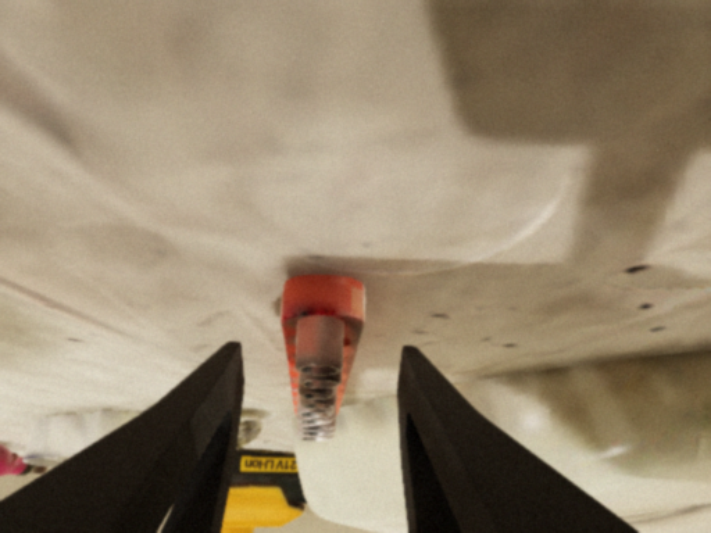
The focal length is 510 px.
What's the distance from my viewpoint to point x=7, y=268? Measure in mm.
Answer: Point x=7, y=268 appears at a camera distance of 101 millimeters.
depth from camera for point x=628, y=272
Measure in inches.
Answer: Looking through the camera, point x=628, y=272 is about 4 inches away.
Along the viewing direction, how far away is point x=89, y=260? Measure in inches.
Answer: From the viewpoint of this photo, point x=89, y=260 is 4 inches away.
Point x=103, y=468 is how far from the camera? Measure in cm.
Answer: The distance from the camera to point x=103, y=468 is 6 centimeters.
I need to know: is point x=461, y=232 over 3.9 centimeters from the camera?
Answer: Yes.
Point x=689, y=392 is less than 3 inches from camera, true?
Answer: No.
